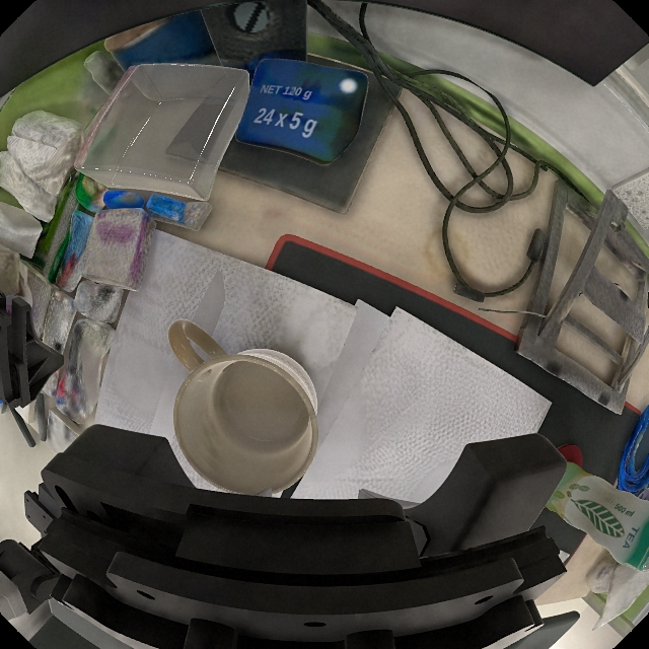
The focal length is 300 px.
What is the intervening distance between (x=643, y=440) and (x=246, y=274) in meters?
0.64

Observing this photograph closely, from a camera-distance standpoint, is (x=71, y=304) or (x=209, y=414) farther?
(x=71, y=304)

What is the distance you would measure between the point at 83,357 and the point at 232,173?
24.6 cm

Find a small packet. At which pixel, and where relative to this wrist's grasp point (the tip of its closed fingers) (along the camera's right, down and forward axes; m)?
(96, 299), offset (-0.221, -0.114, 0.097)

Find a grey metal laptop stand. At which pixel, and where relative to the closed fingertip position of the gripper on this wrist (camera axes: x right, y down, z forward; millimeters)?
(615, 209), offset (303, -207, 47)

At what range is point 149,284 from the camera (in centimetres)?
24.9

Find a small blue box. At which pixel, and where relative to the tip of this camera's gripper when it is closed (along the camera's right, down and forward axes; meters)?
(301, 128), offset (-0.015, -0.258, 0.080)

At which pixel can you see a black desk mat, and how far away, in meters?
(610, 429), 0.261 meters

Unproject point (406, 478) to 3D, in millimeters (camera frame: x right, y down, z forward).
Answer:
(77, 145, 249)

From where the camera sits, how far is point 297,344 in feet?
0.82

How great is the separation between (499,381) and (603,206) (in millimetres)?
215

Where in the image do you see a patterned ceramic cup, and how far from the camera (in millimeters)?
[239, 404], 241 millimeters

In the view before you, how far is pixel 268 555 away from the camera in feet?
0.09

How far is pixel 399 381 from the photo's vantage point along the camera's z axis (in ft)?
0.82

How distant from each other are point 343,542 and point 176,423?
0.539 feet

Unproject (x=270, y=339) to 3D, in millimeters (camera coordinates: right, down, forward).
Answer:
(-46, 12, 249)

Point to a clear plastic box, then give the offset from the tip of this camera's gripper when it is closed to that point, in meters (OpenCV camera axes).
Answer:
(162,121), offset (-0.141, -0.272, 0.059)

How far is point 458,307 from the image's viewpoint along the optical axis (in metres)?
0.26

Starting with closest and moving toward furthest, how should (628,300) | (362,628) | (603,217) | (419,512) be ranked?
1. (362,628)
2. (419,512)
3. (603,217)
4. (628,300)

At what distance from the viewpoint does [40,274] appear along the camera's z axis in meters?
0.24

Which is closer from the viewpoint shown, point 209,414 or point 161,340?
point 209,414

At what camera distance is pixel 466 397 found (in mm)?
253

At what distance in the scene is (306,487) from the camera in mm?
247
